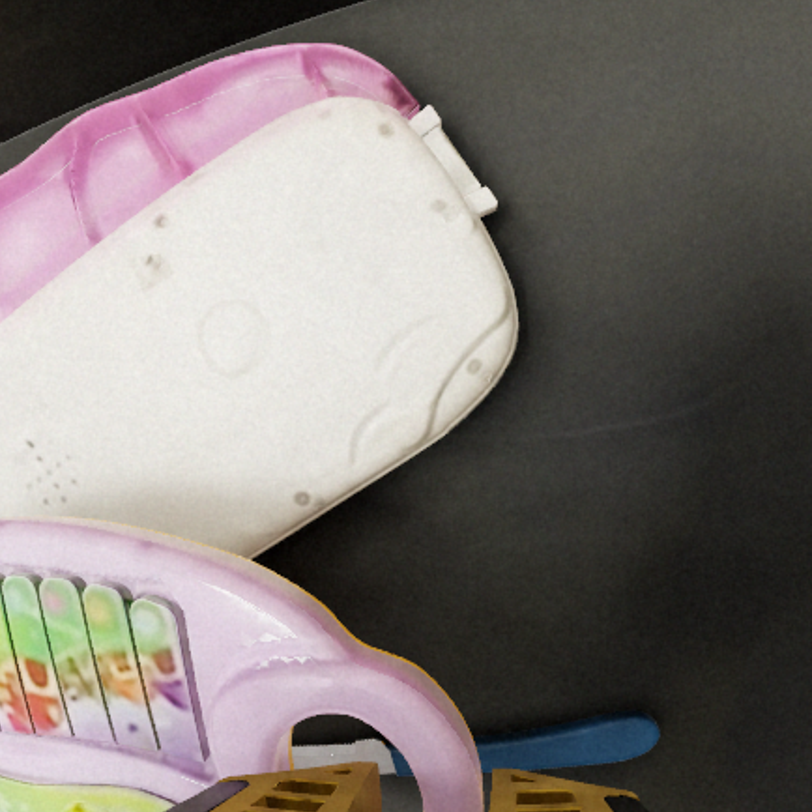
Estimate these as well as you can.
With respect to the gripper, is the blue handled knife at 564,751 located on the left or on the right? From what I can see, right.
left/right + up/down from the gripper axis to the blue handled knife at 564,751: You'd move 3.9 cm to the right and 5.0 cm down.
